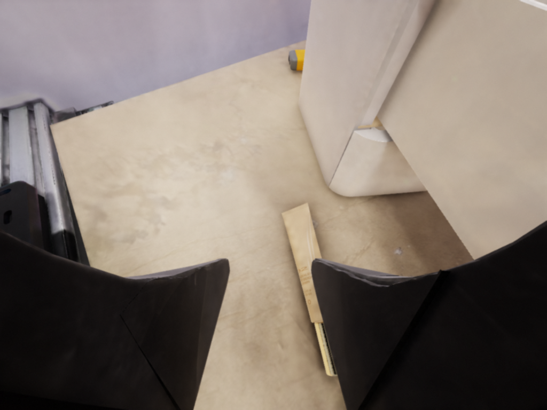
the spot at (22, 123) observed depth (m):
0.260
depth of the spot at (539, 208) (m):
0.065
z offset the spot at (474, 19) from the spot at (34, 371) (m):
0.051
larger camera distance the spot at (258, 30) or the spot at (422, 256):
spot at (258, 30)
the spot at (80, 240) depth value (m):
0.189
